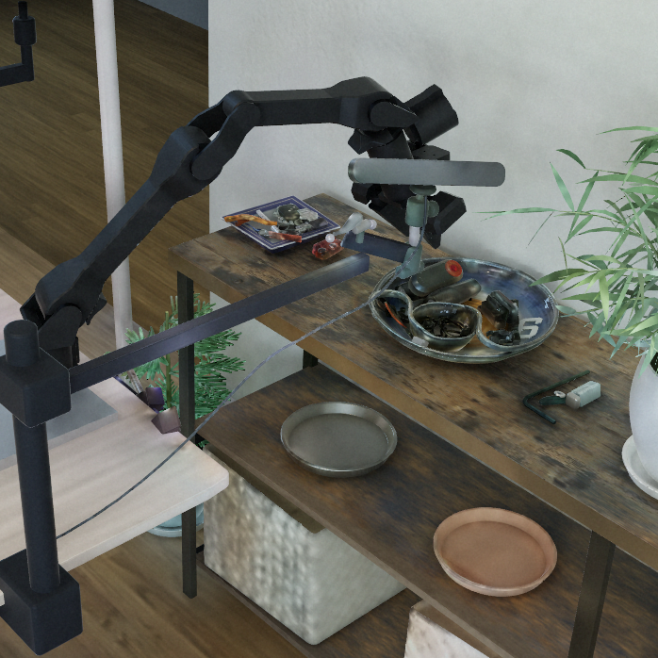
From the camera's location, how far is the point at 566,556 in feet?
6.539

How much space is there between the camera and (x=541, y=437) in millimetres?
1672

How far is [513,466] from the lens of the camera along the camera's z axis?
1631 millimetres

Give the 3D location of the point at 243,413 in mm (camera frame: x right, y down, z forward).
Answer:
(-155, 153, 2288)

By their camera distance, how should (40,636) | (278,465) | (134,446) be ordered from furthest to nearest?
(278,465) > (134,446) > (40,636)

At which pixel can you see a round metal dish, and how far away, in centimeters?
[341, 452], 218.7 centimeters

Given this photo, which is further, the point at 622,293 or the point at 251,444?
the point at 251,444

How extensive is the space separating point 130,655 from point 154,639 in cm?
5.7

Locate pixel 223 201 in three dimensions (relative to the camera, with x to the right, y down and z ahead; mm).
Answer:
(-211, -256, 2533)

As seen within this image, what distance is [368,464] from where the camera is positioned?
216.3 cm

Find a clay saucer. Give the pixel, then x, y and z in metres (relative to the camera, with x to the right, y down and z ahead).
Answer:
(515, 540), at (0.297, 0.337, 2.009)

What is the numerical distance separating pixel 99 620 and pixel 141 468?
92.8 centimetres

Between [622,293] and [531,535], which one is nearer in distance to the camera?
[622,293]

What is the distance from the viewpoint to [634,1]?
1.685 m

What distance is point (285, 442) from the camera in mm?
2177

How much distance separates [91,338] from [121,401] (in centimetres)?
158.8

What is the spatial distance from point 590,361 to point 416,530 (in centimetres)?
41.5

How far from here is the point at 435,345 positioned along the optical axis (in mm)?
1803

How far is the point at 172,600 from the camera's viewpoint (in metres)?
2.456
